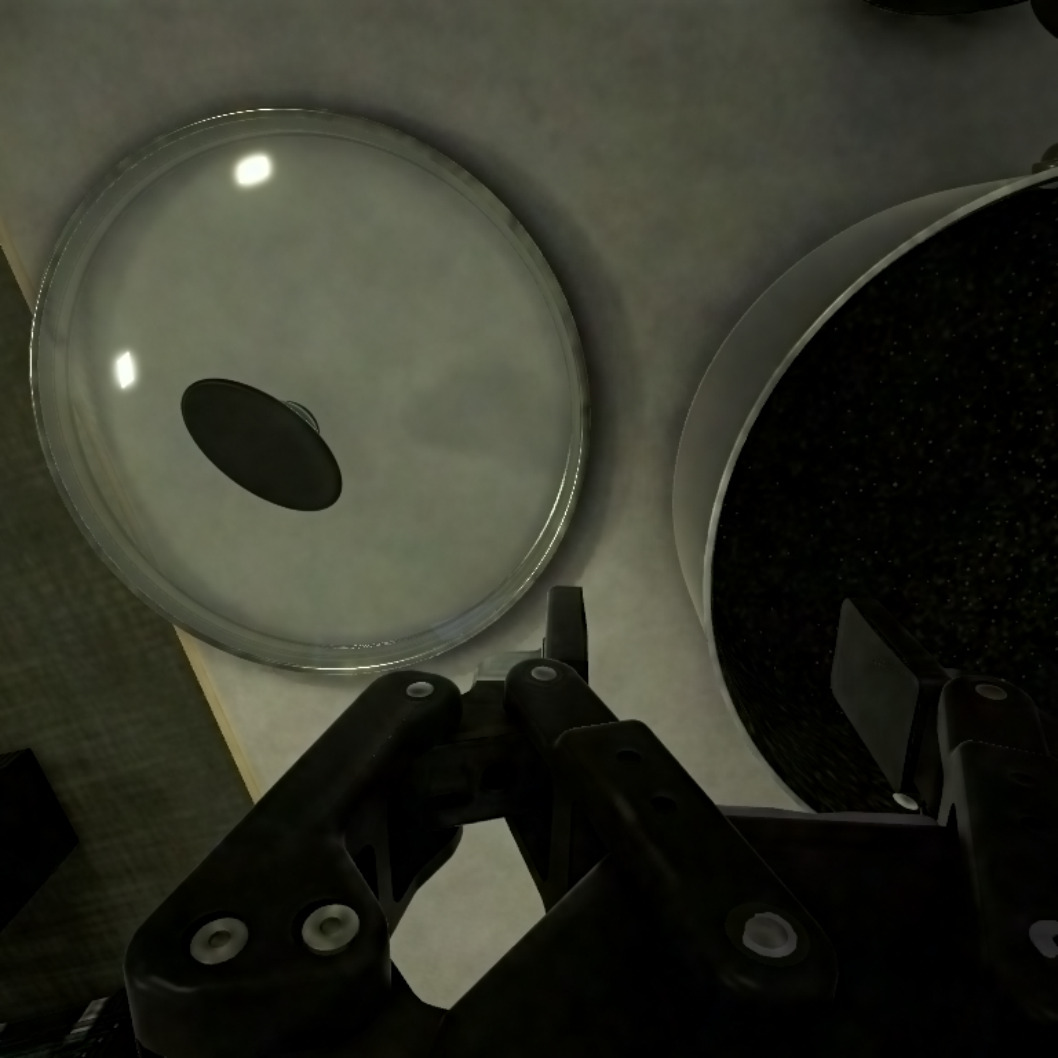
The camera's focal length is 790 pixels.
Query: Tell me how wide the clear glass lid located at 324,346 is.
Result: 9.1 in
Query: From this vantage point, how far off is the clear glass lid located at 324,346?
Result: 11.7 in
